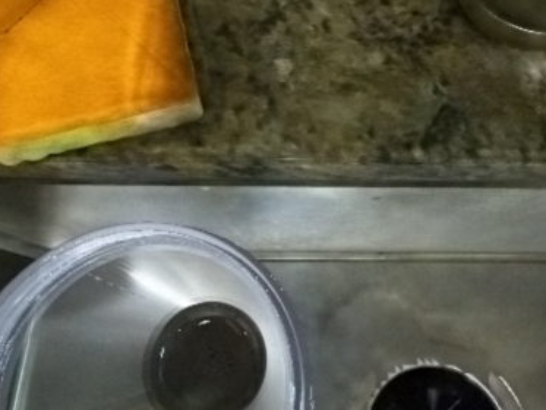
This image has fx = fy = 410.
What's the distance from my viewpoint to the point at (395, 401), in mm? It's about 274 mm away.
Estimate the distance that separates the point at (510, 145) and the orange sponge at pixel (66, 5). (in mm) That's roughly 157 mm.
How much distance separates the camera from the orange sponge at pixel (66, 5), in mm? It's roughly 137 mm from the lens.
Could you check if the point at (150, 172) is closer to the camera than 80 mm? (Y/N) N
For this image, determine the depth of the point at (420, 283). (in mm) The camera is 274 mm from the point at (420, 283).
